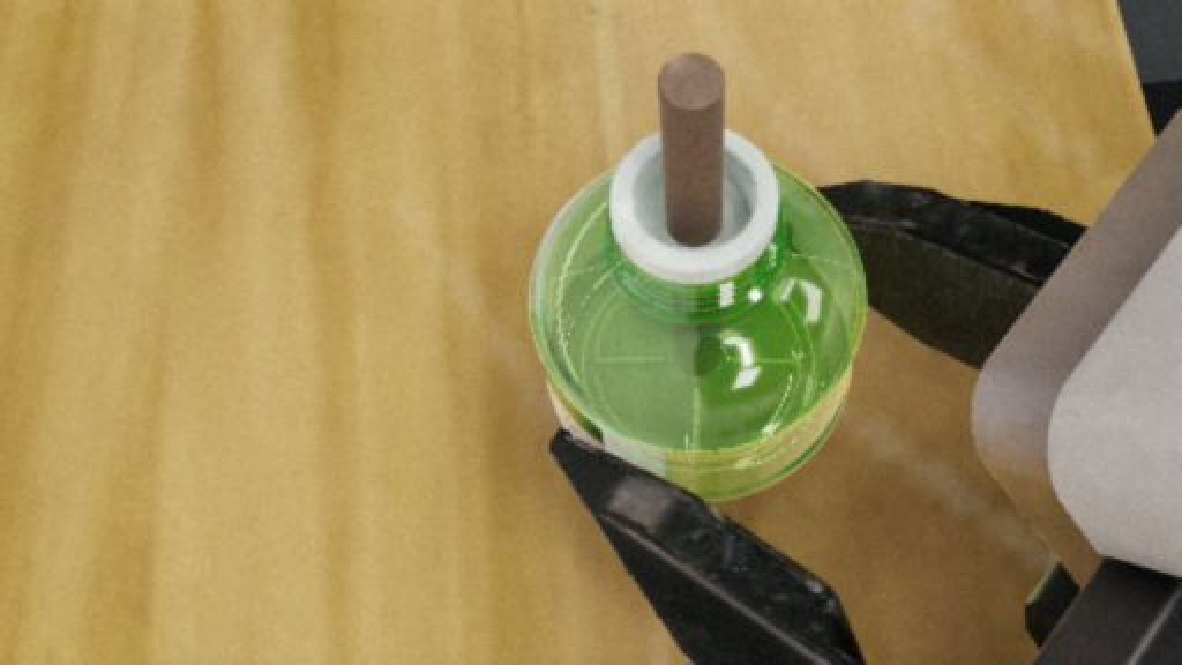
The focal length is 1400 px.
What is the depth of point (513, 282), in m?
0.25
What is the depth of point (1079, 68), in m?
0.26
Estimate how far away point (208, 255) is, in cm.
25.9
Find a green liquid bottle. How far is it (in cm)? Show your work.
Location: (638, 289)
Opposite edges: (604, 450), (798, 175)
Apparent size = √((798 - 604)² + (450 - 175)²) = 337 px
Actual size ≈ 4.5 cm
Distance from the camera = focal length × actual size / apparent size = 1400 × 4.5 / 337 = 18.7 cm
